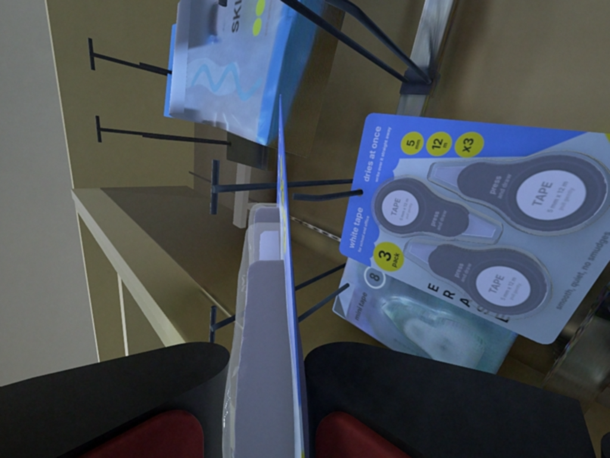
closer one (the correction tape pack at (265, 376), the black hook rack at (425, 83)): The correction tape pack.
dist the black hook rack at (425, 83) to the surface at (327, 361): 0.308 m.
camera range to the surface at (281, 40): 0.183 m.
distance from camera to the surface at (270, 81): 0.191 m.
